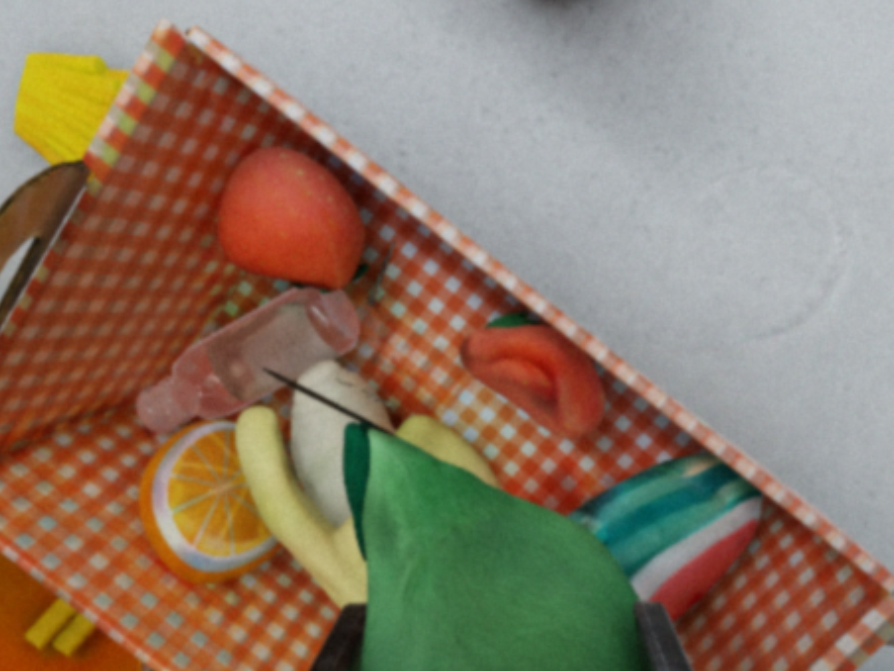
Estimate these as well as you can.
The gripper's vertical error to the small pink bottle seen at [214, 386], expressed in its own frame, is 27 mm up.
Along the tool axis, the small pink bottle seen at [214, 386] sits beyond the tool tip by 169 mm.
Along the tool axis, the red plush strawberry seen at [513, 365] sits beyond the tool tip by 122 mm.
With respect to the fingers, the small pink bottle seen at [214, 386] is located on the left.
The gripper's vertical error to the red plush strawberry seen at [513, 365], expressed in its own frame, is 40 mm up.
